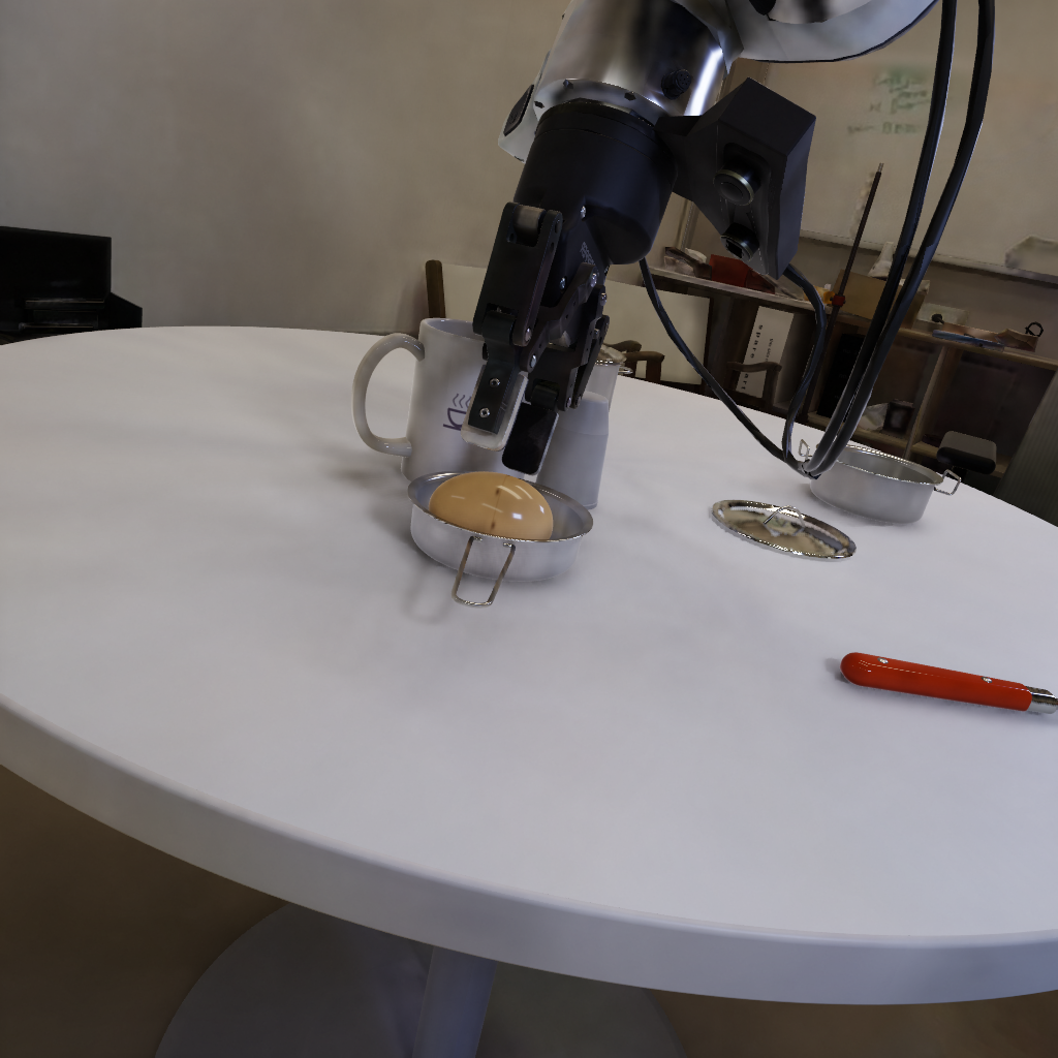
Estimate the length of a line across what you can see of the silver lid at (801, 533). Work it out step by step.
Real span: about 10.0 cm
Endpoints: (714, 504), (856, 551)
Span in the image = sqrt((856 - 714)^2 + (551 - 504)^2) = 150 px
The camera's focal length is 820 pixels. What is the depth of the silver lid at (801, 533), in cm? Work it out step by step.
Depth = focal length * real span / span in the image = 820 * 10.0 / 150 = 54.7 cm
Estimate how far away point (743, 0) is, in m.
0.380
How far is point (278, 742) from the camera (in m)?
0.260
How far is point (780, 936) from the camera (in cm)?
22.5
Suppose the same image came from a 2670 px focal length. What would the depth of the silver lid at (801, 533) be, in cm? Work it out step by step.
Depth = focal length * real span / span in the image = 2670 * 10.0 / 150 = 178.0 cm
